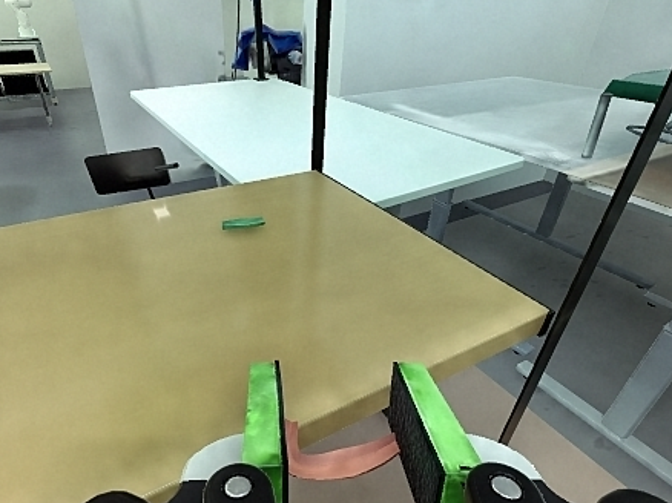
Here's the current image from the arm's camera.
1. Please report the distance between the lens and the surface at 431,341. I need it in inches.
Roughly 6.7 inches
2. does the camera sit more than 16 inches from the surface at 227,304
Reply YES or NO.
NO
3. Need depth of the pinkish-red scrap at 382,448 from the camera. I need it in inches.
Roughly 4.3 inches
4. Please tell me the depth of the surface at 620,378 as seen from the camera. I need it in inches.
Roughly 63.4 inches
